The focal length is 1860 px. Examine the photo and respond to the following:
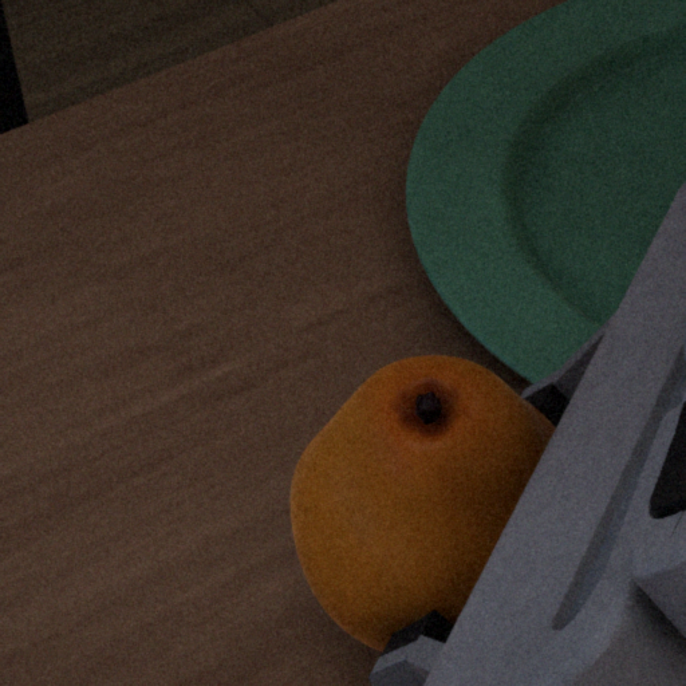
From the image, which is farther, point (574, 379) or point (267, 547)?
point (267, 547)

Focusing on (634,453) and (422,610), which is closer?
(634,453)

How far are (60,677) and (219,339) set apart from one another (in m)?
0.13

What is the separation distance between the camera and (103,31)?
6.268ft

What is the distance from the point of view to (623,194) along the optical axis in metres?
0.59

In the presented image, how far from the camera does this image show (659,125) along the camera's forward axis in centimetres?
61.9

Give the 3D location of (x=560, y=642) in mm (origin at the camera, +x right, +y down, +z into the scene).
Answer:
(36, 49, 304)

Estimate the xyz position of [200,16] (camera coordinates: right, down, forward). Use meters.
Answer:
(-0.147, -0.337, 1.919)

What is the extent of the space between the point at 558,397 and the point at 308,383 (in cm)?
11.5

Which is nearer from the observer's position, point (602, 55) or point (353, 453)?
point (353, 453)

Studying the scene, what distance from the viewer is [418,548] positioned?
398 millimetres

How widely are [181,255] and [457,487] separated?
8.83 inches

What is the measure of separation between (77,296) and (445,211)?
0.389 ft

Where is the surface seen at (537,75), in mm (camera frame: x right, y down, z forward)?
(66, -91, 630)

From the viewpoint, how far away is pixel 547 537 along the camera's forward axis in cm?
35.8

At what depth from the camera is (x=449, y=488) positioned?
392mm

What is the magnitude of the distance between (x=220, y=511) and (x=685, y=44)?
25.3 centimetres

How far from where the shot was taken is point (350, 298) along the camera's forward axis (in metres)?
0.57

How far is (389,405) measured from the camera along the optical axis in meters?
0.40

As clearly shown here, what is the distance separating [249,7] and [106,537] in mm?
1472

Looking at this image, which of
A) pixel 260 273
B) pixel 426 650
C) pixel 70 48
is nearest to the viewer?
pixel 426 650

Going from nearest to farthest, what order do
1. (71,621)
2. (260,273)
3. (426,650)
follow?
(426,650) < (71,621) < (260,273)

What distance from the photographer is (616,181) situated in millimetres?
599
